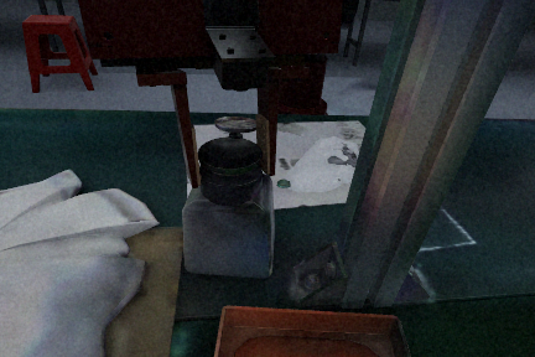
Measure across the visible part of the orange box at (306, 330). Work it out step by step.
Actual size ≈ 12.4 cm
Edge pixels: (218, 330), (403, 330)
Apparent size = 403 - 218 = 185 px
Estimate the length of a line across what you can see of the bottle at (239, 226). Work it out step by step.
Actual size ≈ 6.9 cm
Edge pixels: (183, 226), (274, 226)
Apparent size = 274 - 183 = 91 px
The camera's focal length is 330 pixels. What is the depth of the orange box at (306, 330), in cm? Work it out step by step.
Depth = focal length × actual size / apparent size = 330 × 12.4 / 185 = 22.1 cm
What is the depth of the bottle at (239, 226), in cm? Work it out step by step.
Depth = focal length × actual size / apparent size = 330 × 6.9 / 91 = 25.0 cm
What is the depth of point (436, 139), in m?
0.175
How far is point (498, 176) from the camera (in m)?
0.426
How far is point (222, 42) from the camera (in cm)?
16.3
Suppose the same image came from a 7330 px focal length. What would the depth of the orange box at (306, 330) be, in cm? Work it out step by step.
Depth = focal length × actual size / apparent size = 7330 × 12.4 / 185 = 491.3 cm
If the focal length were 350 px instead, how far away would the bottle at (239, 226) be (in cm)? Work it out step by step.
Depth = focal length × actual size / apparent size = 350 × 6.9 / 91 = 26.5 cm
